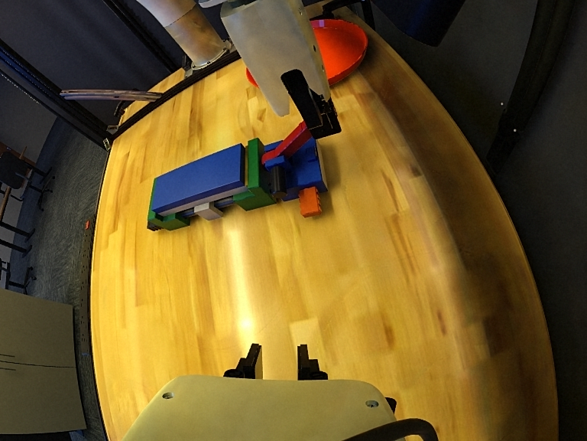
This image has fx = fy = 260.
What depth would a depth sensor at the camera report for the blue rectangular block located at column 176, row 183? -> Roughly 34.7 cm.
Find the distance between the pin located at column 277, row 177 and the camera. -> Roughly 29.9 cm from the viewpoint.
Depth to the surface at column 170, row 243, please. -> About 39.9 cm from the camera.
